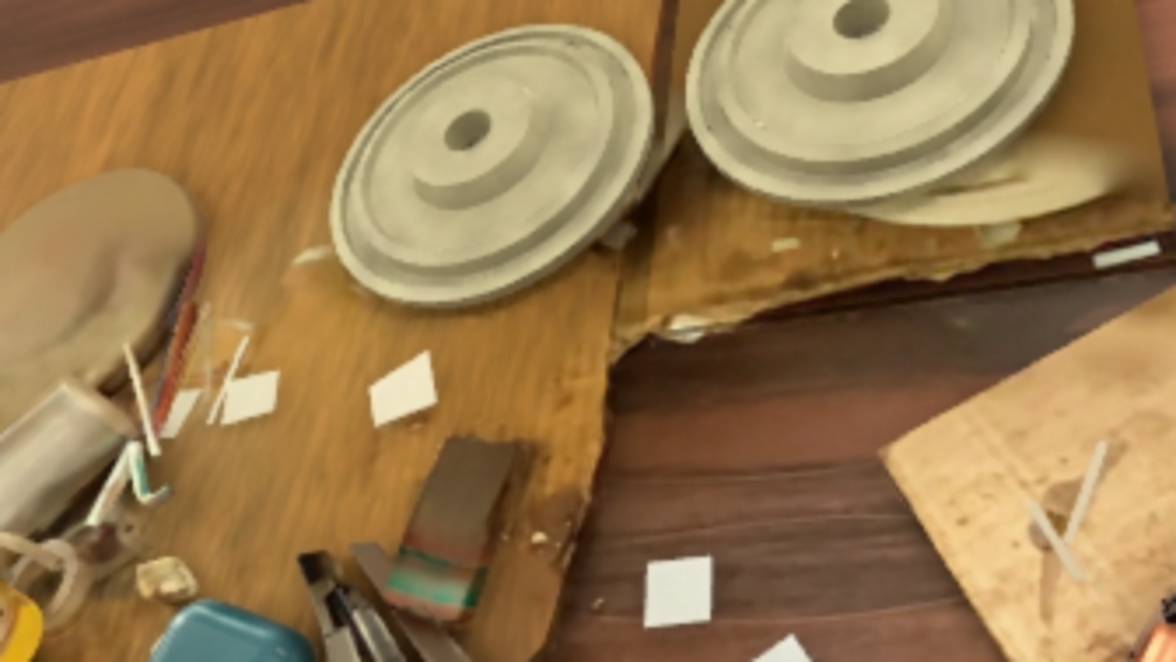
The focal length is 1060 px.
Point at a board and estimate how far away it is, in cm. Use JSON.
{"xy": [726, 257], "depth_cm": 35.8}
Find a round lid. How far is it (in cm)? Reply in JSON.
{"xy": [8, 345], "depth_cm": 44.5}
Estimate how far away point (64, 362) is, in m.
0.43
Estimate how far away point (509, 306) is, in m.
0.38
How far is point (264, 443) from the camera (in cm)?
38.4
